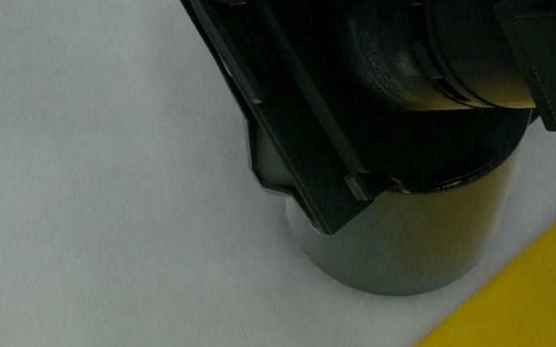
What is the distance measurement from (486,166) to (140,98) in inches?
7.11

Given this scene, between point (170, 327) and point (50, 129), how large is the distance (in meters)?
0.108

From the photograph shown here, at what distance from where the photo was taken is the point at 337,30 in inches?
20.51

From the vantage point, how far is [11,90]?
2.419 feet

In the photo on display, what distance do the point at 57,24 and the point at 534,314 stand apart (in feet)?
0.805

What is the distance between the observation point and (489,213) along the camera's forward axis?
65.3cm

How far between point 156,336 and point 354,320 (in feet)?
0.256

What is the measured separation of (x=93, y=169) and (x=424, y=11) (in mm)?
260

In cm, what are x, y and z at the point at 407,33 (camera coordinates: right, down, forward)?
(3.7, -4.0, 48.8)

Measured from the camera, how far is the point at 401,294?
2.229ft

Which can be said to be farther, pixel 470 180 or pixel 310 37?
pixel 470 180

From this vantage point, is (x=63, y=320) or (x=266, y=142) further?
(x=63, y=320)

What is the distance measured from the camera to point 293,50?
20.68 inches

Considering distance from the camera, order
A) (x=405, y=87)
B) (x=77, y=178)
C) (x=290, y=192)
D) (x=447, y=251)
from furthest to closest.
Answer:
(x=77, y=178), (x=447, y=251), (x=290, y=192), (x=405, y=87)

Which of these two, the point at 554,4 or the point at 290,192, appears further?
the point at 290,192

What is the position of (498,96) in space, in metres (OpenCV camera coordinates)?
(0.061, -0.021, 0.475)

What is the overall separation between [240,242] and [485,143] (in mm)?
107

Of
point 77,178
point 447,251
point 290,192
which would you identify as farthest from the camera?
point 77,178

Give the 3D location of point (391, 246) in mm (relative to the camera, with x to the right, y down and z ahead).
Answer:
(43, 27, 647)

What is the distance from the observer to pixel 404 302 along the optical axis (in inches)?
26.95

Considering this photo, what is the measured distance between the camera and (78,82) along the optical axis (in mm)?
740

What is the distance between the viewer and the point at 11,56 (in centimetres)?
74.7

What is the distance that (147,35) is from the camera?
755mm
